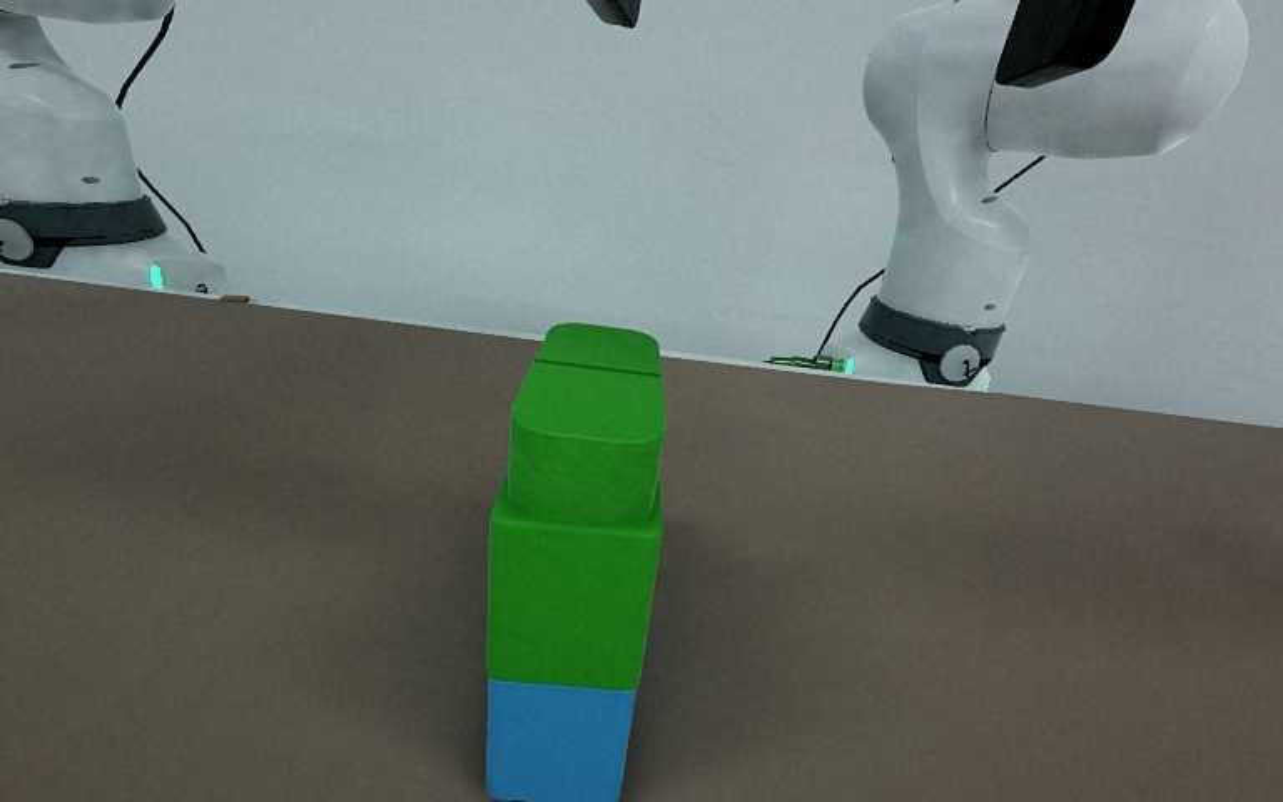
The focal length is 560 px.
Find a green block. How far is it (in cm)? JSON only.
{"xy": [562, 528], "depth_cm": 9.3}
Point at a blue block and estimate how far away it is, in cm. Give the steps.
Location: (593, 729)
Endpoints: (487, 738), (626, 748)
Apparent size = √((626 - 487)² + (748 - 738)²) = 139 px
Real size ≈ 2.9 cm
Distance from the camera = focal length · real size / apparent size = 560 · 2.9 / 139 = 11.7 cm
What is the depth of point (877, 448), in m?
0.305
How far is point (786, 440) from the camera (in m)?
0.301
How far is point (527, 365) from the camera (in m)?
0.352
